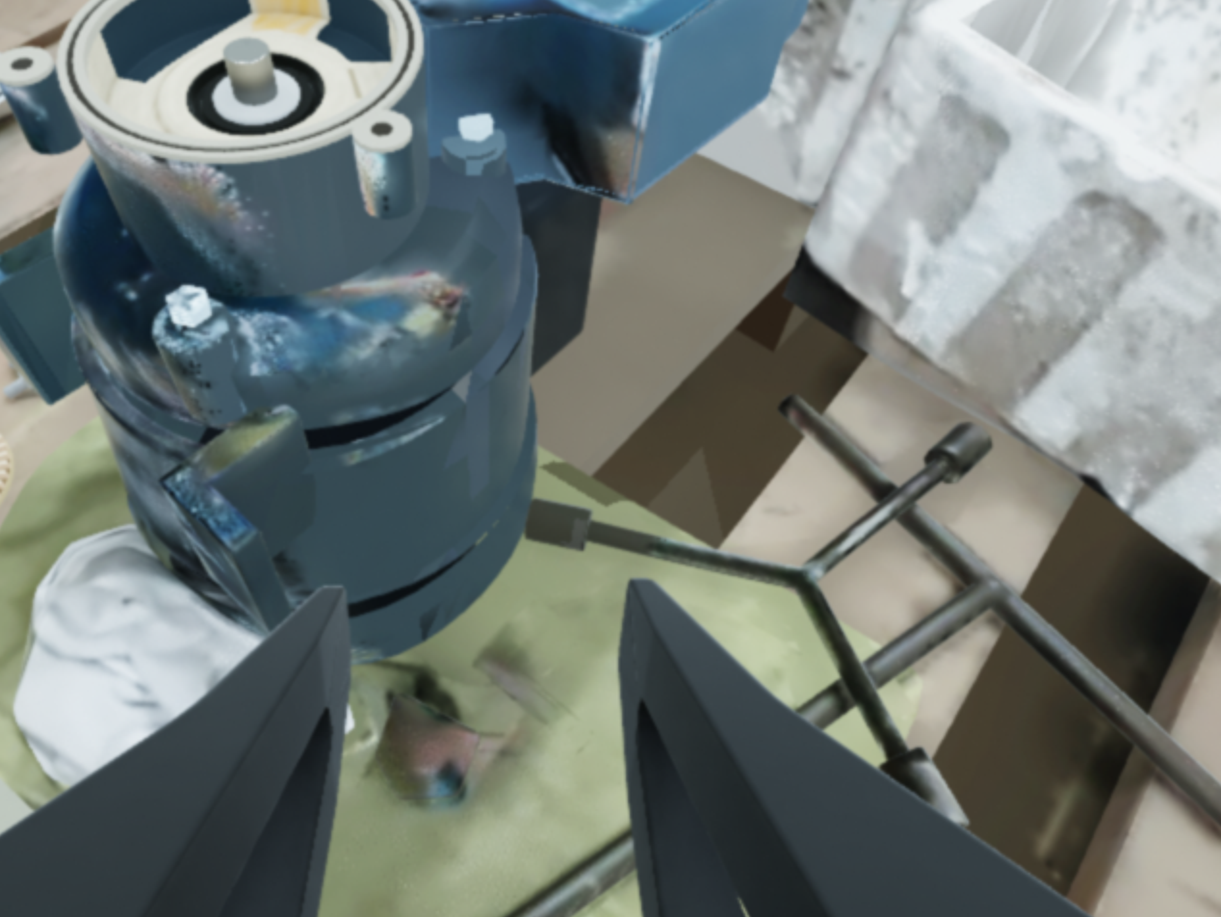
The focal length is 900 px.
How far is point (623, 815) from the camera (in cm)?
28.4
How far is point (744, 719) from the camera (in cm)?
7.3
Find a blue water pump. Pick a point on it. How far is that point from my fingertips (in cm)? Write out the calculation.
Where the fingertips would meet: at (485, 622), depth ≈ 11.3 cm
Blue water pump: at (268, 261), depth ≈ 19.7 cm
Ahead = object depth − fingertip depth = 19.7 − 11.3 = 8.4 cm
Right of the fingertips ≈ -5.0 cm
Down from the fingertips ≈ -6.4 cm
Straight-line distance = √(ahead² + right² + down²) = √(8.4² + (-5.0)² + (-6.4)²) = 11.7 cm
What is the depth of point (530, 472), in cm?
31.3
